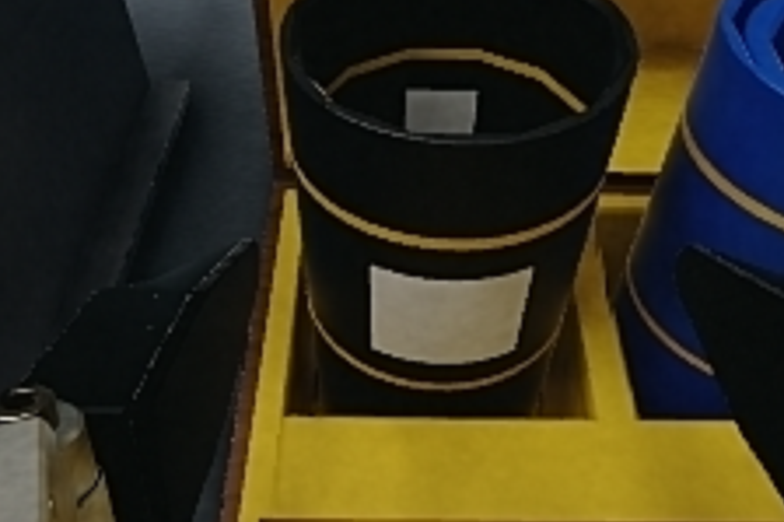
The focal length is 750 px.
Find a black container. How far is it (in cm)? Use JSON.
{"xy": [481, 138], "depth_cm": 11.5}
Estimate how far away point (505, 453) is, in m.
0.16
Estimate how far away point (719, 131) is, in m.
0.14
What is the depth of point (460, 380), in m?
0.16
